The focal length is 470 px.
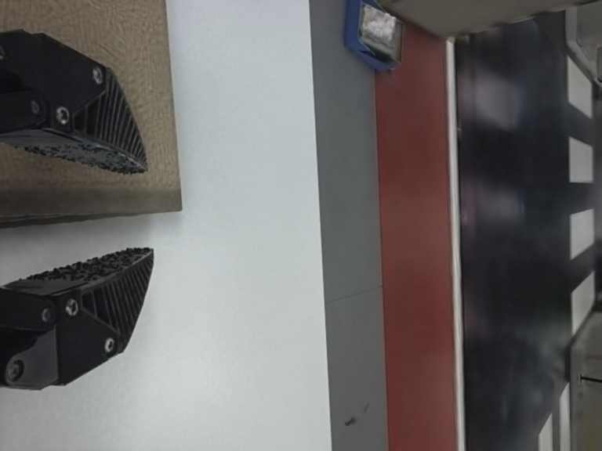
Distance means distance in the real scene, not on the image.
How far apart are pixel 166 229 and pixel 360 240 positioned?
1.676 m

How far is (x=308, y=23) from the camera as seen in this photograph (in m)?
0.339

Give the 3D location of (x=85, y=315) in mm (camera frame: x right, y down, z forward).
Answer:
(-63, 27, 137)

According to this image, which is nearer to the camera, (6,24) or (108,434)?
(6,24)

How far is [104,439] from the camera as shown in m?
0.220

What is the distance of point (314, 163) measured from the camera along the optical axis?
0.345 m

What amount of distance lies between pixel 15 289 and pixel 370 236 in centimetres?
185.3

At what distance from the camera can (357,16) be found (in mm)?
1770

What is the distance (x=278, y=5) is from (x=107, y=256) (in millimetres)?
215

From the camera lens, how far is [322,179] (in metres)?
1.690

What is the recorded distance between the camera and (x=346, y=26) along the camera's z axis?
1803 millimetres

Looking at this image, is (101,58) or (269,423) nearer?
(101,58)

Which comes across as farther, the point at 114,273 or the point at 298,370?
the point at 298,370

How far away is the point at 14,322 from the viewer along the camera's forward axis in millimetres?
107

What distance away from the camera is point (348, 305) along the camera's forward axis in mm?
1816

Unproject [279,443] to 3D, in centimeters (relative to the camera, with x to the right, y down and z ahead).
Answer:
(-1.5, 14.7, 31.5)

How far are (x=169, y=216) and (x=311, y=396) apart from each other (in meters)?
0.179
